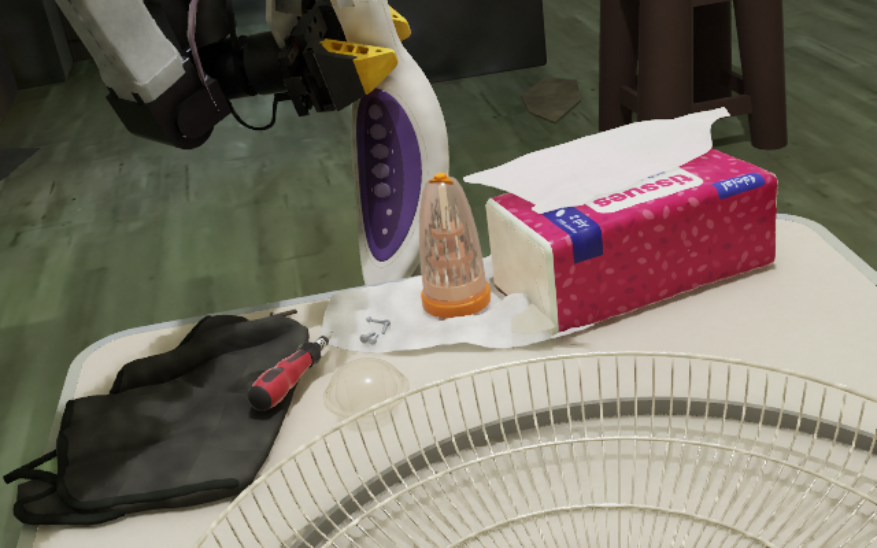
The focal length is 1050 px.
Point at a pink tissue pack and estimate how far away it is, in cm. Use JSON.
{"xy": [563, 251], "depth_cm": 73.5}
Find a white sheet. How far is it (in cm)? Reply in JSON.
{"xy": [517, 310], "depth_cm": 77.7}
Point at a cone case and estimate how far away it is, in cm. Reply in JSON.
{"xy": [454, 313], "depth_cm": 80.5}
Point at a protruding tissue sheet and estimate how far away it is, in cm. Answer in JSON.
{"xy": [563, 163], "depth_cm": 79.6}
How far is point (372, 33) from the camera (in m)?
0.908
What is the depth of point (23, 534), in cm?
64.6
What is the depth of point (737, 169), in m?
0.798
